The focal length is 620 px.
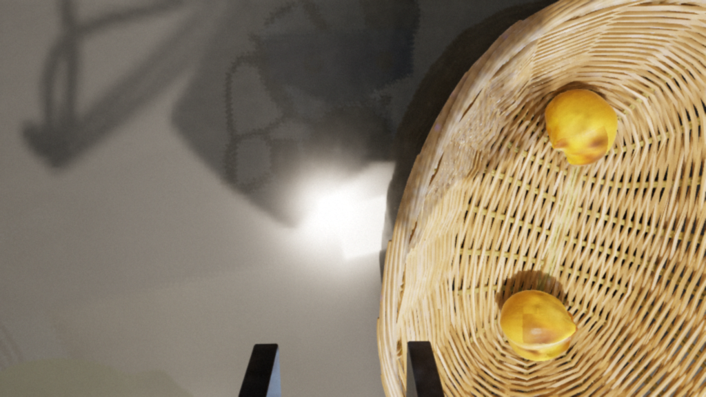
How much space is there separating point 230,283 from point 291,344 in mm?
44

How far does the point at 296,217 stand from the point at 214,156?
48 millimetres

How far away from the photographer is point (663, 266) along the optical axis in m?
0.304

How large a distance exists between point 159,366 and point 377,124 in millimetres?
167

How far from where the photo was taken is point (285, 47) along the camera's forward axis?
27.8 cm

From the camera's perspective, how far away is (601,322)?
303mm

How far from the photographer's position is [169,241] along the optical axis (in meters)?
0.301

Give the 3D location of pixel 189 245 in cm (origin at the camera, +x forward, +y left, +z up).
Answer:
(30.2, 8.0, -2.3)

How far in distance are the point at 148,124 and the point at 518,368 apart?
0.215 metres

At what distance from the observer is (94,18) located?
275 millimetres

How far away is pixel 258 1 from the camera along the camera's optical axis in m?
0.273

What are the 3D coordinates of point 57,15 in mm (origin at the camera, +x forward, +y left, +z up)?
(275, 132, 82)

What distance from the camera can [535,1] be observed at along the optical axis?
0.896ft

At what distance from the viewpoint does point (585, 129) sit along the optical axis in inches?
10.07

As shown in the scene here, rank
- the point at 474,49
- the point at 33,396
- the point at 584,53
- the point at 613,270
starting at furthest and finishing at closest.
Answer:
the point at 33,396
the point at 613,270
the point at 474,49
the point at 584,53

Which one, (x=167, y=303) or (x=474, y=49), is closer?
(x=474, y=49)

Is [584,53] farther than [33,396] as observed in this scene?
No

